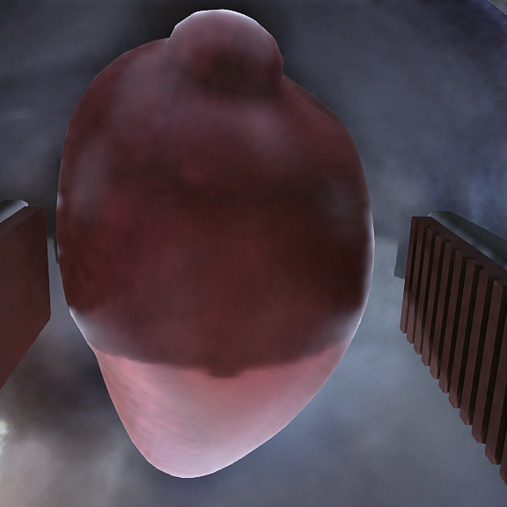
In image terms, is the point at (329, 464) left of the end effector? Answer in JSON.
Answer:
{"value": false}
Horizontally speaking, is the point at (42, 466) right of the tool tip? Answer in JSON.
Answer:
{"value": false}
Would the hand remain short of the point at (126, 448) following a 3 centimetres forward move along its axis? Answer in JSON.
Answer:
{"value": false}
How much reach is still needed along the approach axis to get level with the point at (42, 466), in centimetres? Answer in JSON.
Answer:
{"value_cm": 0.7}
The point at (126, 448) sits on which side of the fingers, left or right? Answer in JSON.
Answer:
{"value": "left"}
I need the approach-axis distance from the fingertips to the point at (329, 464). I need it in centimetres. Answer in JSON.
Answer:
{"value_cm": 1.2}
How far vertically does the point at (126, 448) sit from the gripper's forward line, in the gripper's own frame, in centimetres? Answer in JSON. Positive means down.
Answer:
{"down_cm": 4.7}
